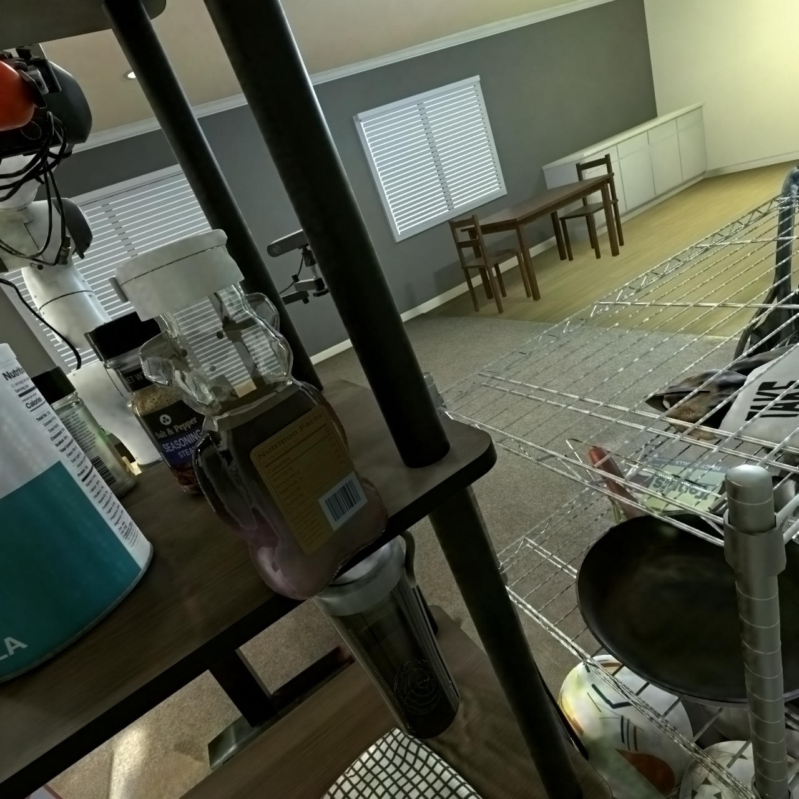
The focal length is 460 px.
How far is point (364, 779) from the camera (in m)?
0.45
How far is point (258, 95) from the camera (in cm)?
19.4
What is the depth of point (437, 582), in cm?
160.5
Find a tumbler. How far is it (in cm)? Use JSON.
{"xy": [427, 701], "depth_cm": 45.3}
